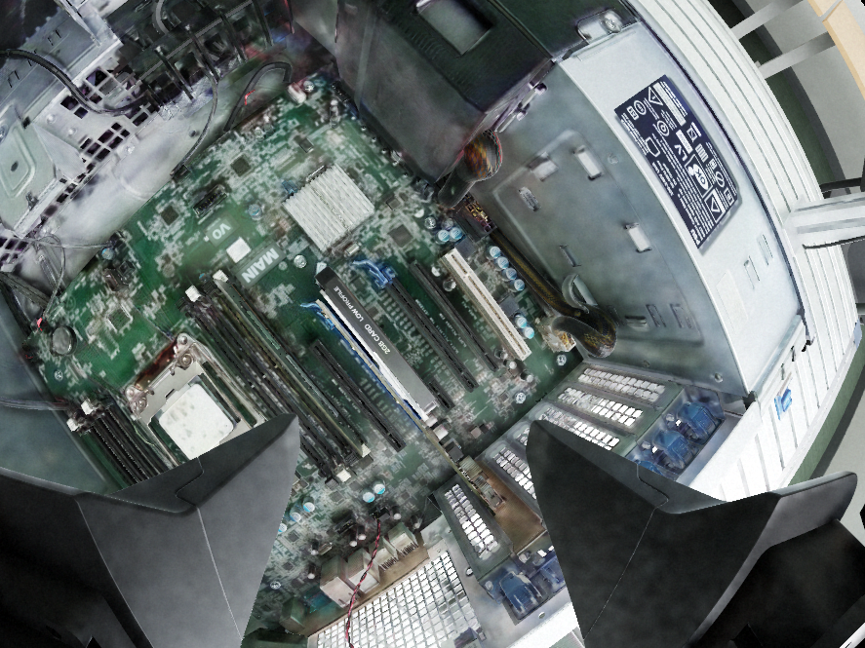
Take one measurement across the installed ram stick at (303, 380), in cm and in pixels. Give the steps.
Physical size ≈ 13.4 cm
Edges: (218, 278), (362, 451)
Apparent size = √((362 − 218)² + (451 − 278)²) = 225 px
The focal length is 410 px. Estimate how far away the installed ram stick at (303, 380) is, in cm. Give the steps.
Depth = focal length × physical size / apparent size = 410 × 13.4 / 225 = 24.4 cm
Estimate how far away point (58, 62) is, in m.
0.15
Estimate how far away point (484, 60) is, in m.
0.13
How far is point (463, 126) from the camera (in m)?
0.16
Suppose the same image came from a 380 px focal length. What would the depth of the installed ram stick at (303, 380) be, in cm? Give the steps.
Depth = focal length × physical size / apparent size = 380 × 13.4 / 225 = 22.6 cm
